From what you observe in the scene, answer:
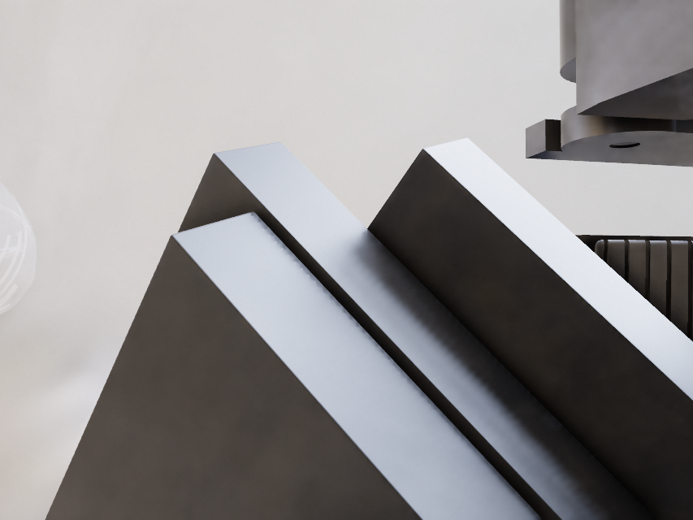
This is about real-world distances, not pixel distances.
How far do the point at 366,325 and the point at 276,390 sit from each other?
18 mm

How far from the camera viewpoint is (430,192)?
0.339ft

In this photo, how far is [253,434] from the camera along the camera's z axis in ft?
0.301

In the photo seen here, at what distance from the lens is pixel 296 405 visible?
0.278ft

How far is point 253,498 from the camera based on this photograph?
0.096m

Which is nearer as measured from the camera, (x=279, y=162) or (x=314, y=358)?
(x=314, y=358)

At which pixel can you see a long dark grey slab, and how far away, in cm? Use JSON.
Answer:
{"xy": [599, 335], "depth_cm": 9.3}

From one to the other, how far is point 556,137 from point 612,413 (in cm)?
5.0

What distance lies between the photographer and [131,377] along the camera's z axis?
0.107 meters

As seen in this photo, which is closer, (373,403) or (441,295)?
(373,403)

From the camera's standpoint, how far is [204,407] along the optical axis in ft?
0.318

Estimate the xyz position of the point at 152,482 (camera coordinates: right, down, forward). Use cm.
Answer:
(-3.4, 3.9, 11.2)

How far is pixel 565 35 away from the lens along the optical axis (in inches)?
2.47

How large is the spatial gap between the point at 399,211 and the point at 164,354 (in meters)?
0.045

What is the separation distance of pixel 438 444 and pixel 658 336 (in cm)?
3.9

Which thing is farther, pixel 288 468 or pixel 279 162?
pixel 279 162

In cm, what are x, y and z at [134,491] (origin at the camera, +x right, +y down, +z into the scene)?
(-3.9, 4.2, 11.7)

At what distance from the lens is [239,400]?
0.300 feet
